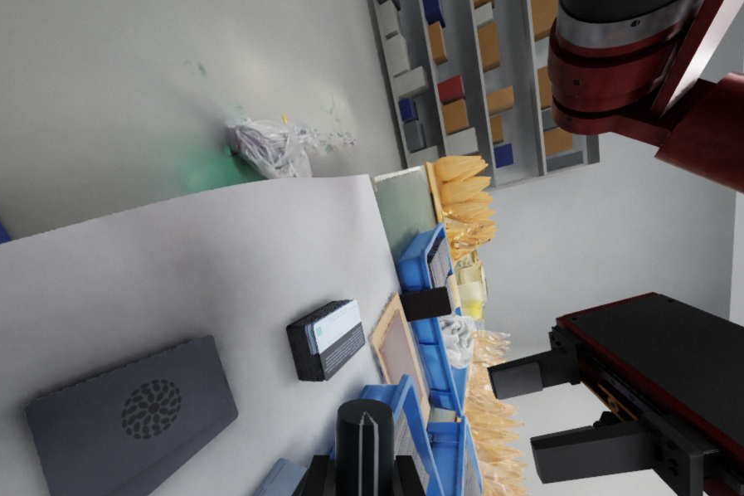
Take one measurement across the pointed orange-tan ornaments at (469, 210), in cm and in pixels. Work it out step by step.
Actual size ~ 33.0 cm
Opposite edges: (459, 156), (477, 248)
Apparent size = sqrt((477 - 459)**2 + (248 - 156)**2) = 94 px
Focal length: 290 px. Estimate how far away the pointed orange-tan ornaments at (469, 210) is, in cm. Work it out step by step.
Distance from the camera = focal length * actual size / apparent size = 290 * 33.0 / 94 = 101.8 cm
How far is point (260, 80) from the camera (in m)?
1.405
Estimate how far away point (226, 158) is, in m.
1.173
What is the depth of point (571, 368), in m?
0.234
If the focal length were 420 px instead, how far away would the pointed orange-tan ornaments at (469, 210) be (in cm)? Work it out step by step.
Distance from the camera = focal length * actual size / apparent size = 420 * 33.0 / 94 = 147.4 cm
